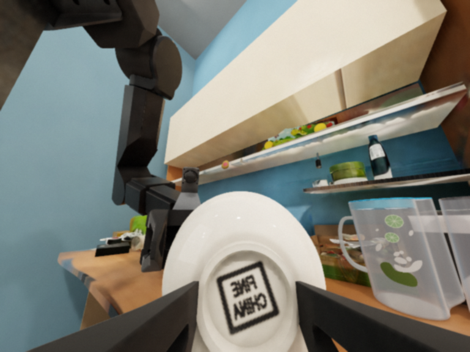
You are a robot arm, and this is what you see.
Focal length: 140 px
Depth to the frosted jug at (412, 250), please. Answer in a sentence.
As far as I can tell, the frosted jug at (412, 250) is 25.6 cm from the camera.

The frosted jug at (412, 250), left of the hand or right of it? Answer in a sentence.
Compared with the jaws, the frosted jug at (412, 250) is off to the right.

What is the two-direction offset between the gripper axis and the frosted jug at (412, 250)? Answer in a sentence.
The in-plane displacement from the gripper axis to the frosted jug at (412, 250) amounts to 31.2 cm right and 6.0 cm down.

